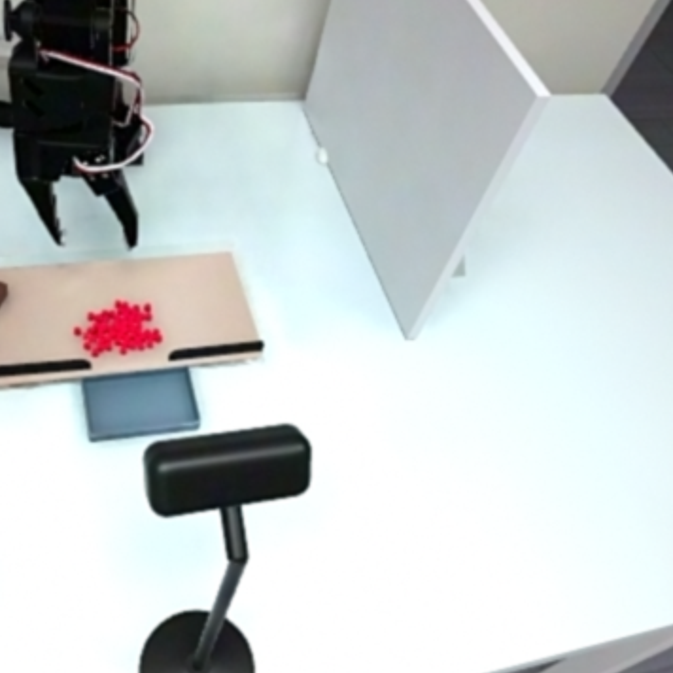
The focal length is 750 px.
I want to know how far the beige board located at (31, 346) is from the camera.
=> About 53.9 centimetres
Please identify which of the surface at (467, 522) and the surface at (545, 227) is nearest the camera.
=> The surface at (467, 522)
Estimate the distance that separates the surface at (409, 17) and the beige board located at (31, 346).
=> About 39.4 centimetres
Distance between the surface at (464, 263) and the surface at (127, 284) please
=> About 31.2 centimetres
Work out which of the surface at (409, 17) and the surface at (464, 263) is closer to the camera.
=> The surface at (409, 17)
